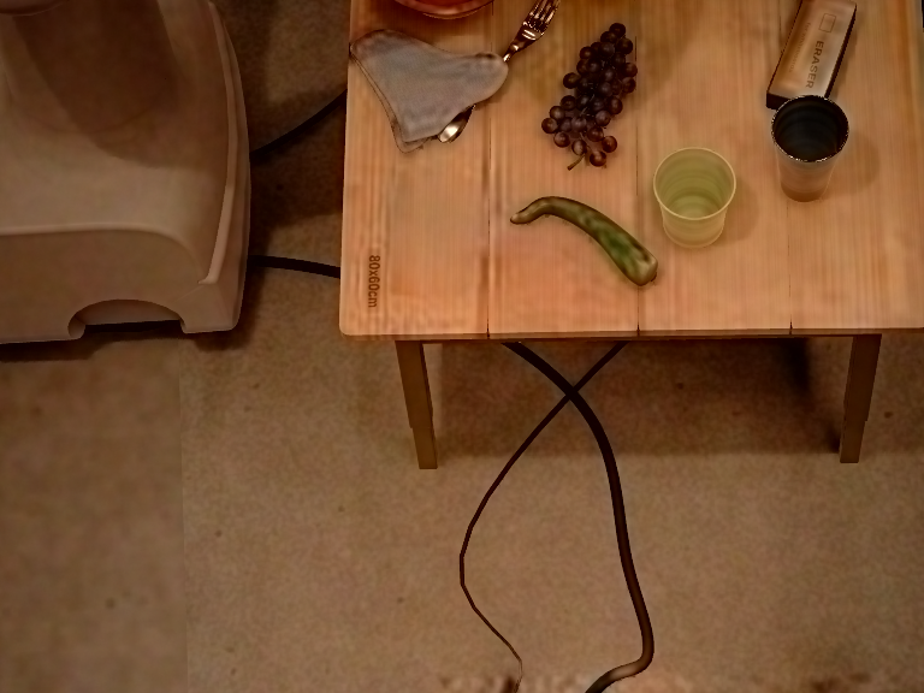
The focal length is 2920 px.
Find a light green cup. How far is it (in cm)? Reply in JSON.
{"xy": [703, 207], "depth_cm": 289.7}
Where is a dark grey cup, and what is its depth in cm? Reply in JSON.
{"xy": [800, 161], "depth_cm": 279.7}
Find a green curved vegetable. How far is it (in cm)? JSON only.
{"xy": [573, 211], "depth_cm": 288.2}
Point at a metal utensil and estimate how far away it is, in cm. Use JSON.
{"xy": [529, 37], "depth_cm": 299.4}
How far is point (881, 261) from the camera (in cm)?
286.4
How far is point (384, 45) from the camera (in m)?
2.990
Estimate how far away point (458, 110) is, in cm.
294.8
